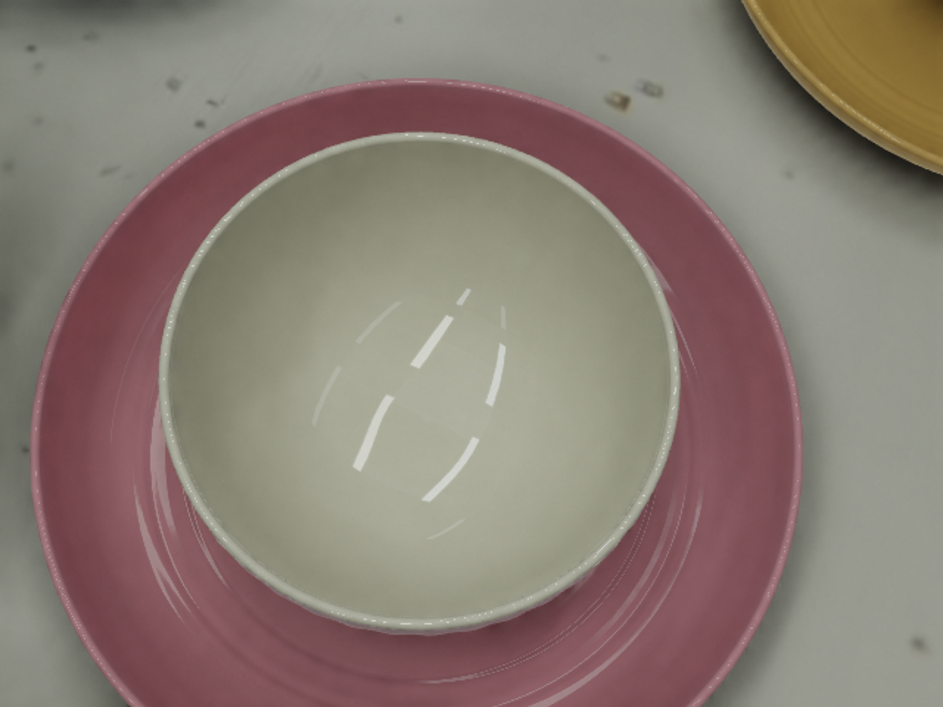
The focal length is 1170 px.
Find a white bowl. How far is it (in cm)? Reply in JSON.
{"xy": [404, 396], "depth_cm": 31.8}
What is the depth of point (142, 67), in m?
0.36
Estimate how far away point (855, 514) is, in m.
0.33
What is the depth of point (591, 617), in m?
0.31
